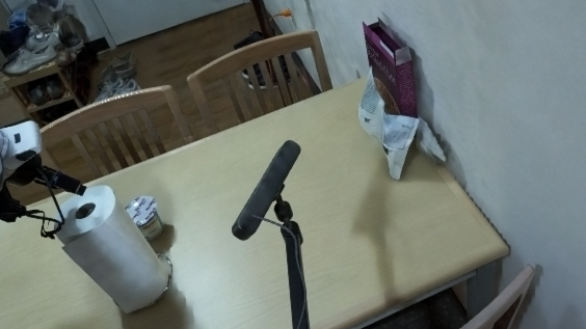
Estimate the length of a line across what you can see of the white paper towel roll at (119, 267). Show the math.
Physical span ~ 31.6 cm
Opposite edges: (71, 196), (146, 306)
Apparent span = sqrt((146 - 71)**2 + (306 - 196)**2) = 133 px
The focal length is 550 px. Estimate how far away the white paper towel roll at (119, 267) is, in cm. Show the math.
Depth = focal length * physical span / apparent span = 550 * 31.6 / 133 = 130.7 cm
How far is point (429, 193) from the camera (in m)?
1.43
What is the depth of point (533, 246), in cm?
120.4
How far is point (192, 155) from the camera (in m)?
1.68
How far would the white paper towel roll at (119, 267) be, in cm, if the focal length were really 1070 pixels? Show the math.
Depth = focal length * physical span / apparent span = 1070 * 31.6 / 133 = 254.2 cm
